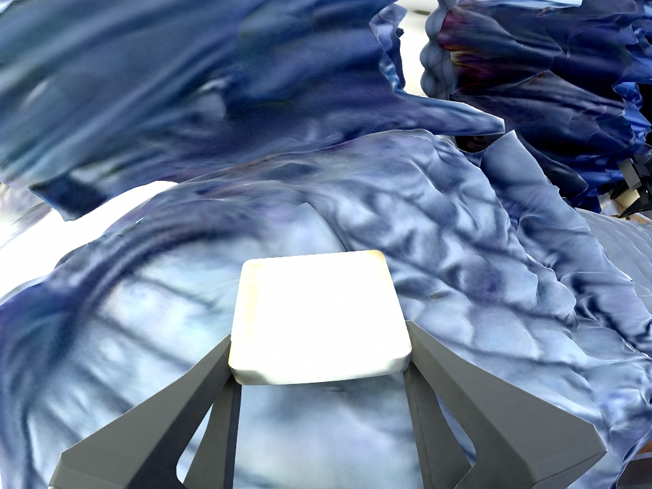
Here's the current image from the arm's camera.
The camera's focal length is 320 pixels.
The difference in camera distance, the spot at (x=123, y=163) minus the spot at (x=496, y=382), is 19.8 cm.
Along the camera's viewing axis, the spot at (x=153, y=83) is 19.2 cm out.
Between the spot at (x=170, y=234) and the spot at (x=269, y=124), the greater distance from the camera belongs to the spot at (x=269, y=124).
The z-distance from the camera to the spot at (x=645, y=260) is 25.7 cm.
Looking through the camera, the spot at (x=565, y=77) is about 30.2 cm away.
